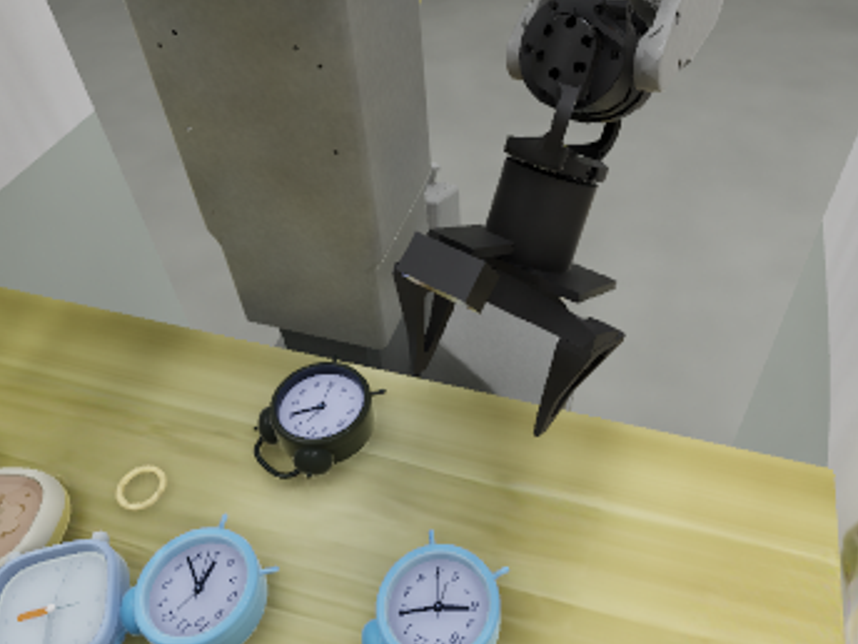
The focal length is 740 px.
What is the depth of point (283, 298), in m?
0.756
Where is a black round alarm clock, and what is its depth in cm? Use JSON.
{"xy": [298, 413], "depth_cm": 63.0}
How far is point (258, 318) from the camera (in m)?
0.793
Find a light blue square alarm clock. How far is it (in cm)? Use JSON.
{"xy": [51, 637], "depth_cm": 50.6}
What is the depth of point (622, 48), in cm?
38.2
